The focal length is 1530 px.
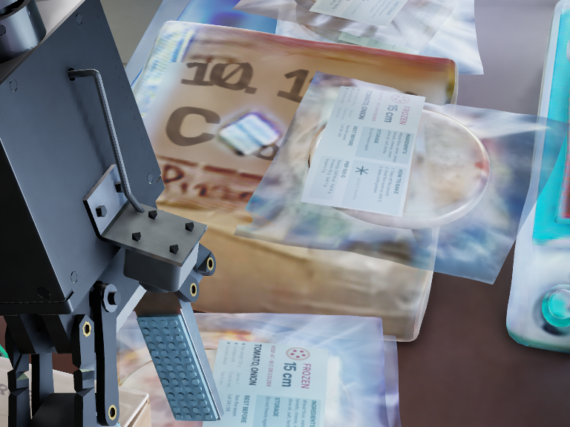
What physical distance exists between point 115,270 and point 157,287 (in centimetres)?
2.8

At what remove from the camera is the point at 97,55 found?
1.990 ft

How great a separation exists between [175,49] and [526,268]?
344 millimetres

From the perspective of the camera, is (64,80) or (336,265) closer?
(64,80)

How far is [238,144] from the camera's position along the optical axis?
1142mm

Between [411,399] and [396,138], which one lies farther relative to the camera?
[396,138]

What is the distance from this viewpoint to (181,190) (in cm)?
108.9

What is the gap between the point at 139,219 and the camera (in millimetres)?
610

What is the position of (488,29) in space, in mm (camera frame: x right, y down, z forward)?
(195, -177, 1466)

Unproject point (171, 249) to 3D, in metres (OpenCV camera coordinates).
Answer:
(-0.044, 0.014, 0.596)

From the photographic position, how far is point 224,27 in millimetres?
1245

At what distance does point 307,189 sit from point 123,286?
46.1 cm

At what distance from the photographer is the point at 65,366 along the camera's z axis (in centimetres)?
106.1

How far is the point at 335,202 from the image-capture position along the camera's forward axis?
1071mm

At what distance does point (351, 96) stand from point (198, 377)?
51.1 centimetres

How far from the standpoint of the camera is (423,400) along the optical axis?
40.80 inches

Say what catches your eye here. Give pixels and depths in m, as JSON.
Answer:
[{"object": "clear plastic pouch", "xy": [366, 152], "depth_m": 1.111}]

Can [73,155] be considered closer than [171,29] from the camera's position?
Yes
